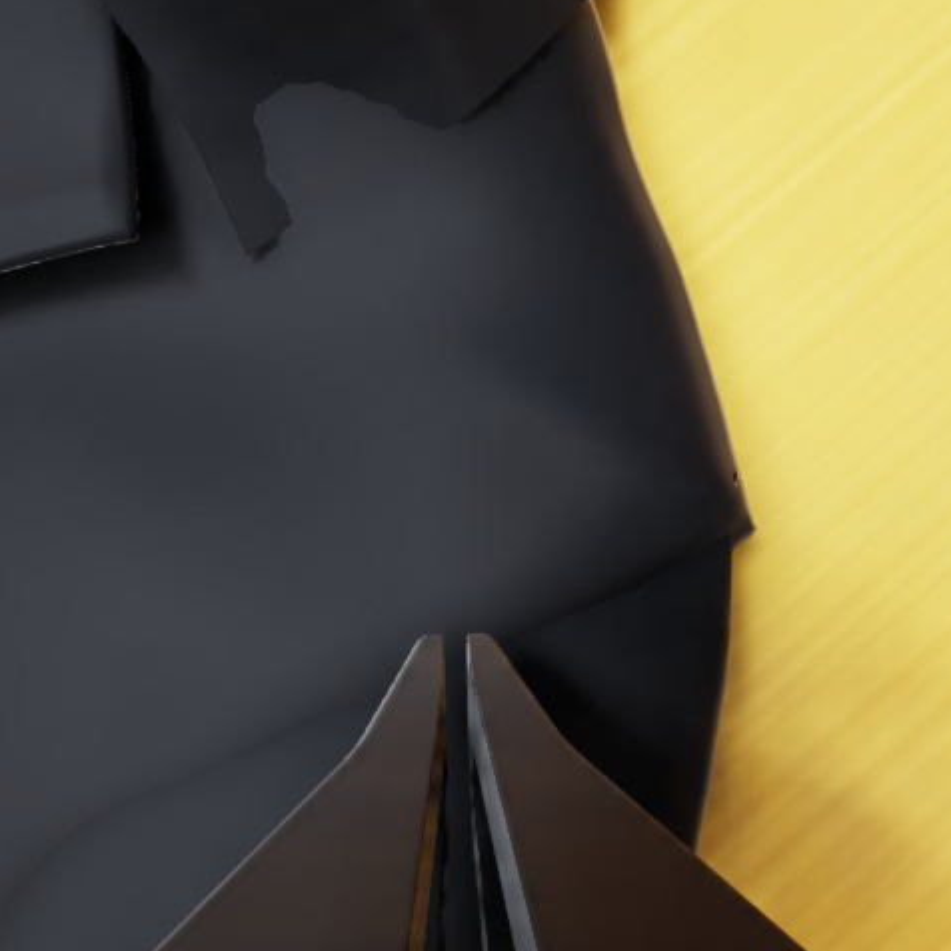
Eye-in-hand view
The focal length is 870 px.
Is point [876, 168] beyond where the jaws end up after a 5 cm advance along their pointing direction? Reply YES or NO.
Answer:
YES
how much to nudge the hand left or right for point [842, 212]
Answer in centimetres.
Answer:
About 7 cm to the right.
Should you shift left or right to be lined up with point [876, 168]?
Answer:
Right, I think.
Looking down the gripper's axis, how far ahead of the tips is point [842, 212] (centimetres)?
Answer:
About 8 cm along the axis.
